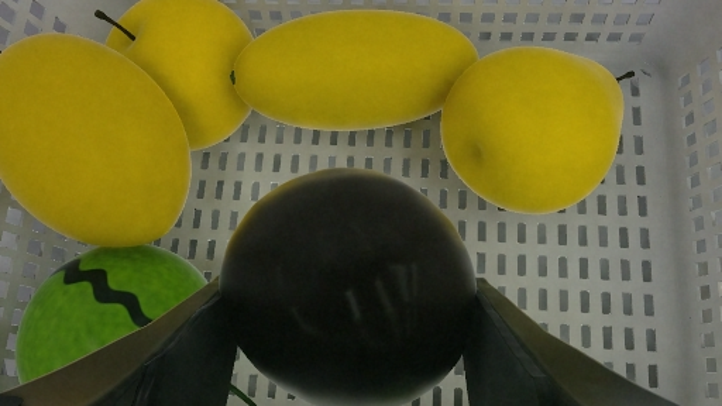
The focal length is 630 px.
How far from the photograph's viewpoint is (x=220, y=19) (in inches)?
11.15

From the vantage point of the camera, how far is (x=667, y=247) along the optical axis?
297 millimetres

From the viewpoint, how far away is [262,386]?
0.963 ft

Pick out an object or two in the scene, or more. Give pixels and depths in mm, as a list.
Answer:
- long yellow fake fruit (415, 79): 274 mm
- black fake fruit (356, 272): 116 mm

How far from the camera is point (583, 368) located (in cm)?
9.3

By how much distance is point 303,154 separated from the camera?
0.326m

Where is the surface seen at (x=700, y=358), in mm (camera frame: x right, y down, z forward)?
(147, 67, 272)

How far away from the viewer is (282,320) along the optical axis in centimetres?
11.9

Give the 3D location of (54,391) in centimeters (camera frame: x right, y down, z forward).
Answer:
(-3.9, 2.4, 8.0)

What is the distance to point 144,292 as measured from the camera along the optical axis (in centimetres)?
23.8

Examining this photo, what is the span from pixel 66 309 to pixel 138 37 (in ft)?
0.398

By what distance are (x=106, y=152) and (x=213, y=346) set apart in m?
0.125

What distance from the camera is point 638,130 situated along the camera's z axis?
315mm

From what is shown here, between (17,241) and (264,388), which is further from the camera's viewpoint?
(264,388)

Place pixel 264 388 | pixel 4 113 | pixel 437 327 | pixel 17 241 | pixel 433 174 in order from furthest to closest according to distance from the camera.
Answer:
pixel 433 174
pixel 264 388
pixel 17 241
pixel 4 113
pixel 437 327

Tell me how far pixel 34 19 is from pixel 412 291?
24.6 centimetres

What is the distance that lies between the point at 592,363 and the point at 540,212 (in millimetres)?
182

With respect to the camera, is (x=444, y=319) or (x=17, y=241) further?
(x=17, y=241)
